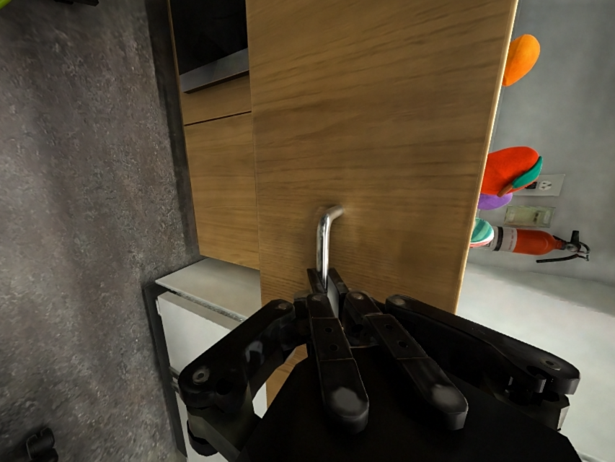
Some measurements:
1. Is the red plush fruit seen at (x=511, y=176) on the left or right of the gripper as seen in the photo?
Right.
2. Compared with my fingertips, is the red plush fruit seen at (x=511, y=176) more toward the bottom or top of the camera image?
Top.
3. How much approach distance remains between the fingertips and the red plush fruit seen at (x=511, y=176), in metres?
Approximately 0.205 m.
